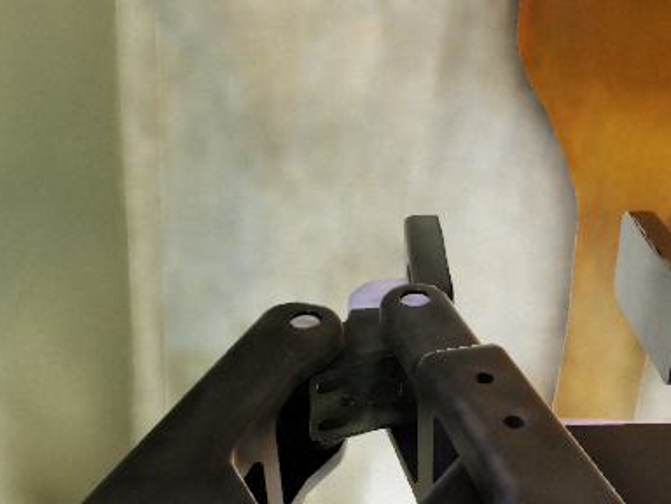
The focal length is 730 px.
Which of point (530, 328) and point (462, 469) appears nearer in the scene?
point (462, 469)

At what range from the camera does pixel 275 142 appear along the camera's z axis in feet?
0.72

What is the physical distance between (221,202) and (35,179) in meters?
0.06

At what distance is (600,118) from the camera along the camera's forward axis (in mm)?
184

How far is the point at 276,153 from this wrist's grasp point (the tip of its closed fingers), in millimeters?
86

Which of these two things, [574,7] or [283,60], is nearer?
[574,7]

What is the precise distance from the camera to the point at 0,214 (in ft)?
0.56

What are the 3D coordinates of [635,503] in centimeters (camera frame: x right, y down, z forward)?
(3.4, 2.8, 8.1)

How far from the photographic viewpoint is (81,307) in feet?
0.70

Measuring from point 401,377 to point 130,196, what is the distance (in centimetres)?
14.0

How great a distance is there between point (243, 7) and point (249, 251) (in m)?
0.08

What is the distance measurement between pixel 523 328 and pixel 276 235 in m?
0.08

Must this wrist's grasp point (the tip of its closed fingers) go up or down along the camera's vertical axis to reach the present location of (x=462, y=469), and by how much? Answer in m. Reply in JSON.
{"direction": "down", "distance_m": 0.027}

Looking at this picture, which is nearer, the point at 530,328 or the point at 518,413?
the point at 518,413

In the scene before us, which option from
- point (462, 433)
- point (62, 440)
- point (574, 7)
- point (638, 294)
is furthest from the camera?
point (62, 440)

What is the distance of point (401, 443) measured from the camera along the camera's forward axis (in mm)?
123

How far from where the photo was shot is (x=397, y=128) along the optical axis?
20.9cm

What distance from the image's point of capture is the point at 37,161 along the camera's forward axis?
18.0cm

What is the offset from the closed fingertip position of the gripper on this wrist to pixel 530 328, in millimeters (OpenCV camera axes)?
(18, 25, 63)

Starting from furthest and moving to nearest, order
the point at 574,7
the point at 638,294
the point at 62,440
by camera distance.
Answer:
the point at 62,440
the point at 574,7
the point at 638,294

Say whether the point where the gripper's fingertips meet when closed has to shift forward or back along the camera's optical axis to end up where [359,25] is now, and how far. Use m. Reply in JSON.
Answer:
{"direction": "forward", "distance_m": 0.031}

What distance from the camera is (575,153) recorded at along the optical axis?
0.19 metres

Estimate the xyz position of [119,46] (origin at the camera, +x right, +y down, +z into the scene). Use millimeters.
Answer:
(-61, -58, 208)

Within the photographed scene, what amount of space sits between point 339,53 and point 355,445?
142 millimetres

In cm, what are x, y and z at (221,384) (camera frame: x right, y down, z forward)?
(-1.6, 1.9, 10.3)

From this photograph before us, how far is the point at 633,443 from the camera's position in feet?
0.30
